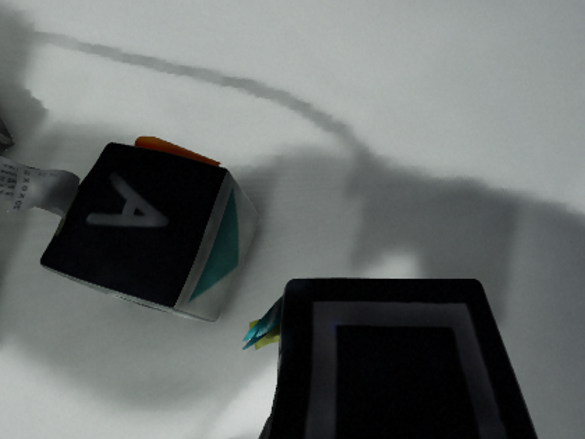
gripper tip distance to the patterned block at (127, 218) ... 164 mm
